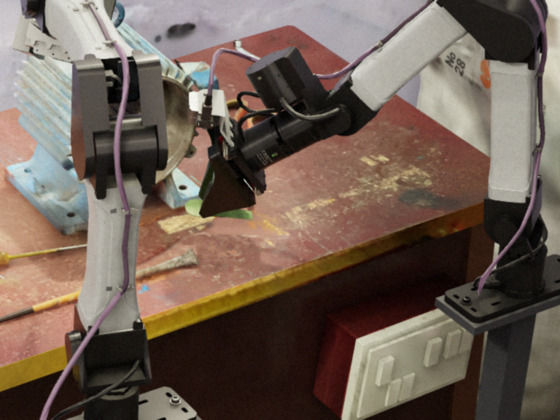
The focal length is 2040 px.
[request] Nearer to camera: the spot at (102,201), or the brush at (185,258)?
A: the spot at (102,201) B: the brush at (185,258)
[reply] A
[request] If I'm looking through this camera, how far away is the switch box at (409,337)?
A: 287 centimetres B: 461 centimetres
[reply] A
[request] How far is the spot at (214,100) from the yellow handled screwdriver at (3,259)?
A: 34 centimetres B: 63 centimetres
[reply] A
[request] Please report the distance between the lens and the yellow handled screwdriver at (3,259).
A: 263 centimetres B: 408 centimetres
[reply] A
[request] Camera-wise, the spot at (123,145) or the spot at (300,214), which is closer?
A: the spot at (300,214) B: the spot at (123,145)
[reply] B
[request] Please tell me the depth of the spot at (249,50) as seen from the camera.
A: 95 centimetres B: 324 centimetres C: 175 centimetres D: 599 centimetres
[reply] B
